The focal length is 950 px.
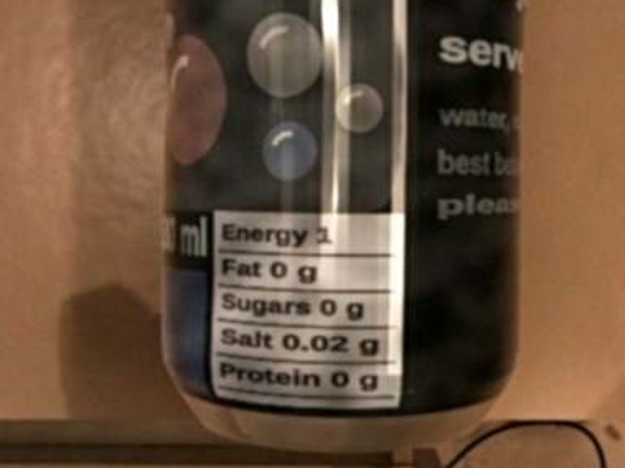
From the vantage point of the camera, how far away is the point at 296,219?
144 millimetres

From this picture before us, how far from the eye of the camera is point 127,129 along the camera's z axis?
208mm

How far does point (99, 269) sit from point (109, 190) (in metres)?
0.018

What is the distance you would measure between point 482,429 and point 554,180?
0.879 m

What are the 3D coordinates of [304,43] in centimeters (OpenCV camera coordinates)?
(-0.1, -2.9, 14.3)

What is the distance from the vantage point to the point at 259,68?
0.477ft

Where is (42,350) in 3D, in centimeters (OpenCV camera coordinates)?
(-6.0, 2.6, 21.1)

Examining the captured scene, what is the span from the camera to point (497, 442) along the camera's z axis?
1.046m

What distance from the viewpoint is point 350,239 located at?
143 millimetres

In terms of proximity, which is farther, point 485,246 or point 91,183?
point 91,183

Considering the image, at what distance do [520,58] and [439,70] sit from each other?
2.3 cm

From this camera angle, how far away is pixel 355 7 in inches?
5.58

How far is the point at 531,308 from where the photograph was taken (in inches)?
8.24

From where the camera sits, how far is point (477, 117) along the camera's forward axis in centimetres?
14.9

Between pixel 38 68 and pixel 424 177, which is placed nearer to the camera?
pixel 424 177

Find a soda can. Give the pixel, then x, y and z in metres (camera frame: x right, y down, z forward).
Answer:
[409, 121], at (0.015, -0.017, 0.144)

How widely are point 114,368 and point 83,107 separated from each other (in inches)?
2.29
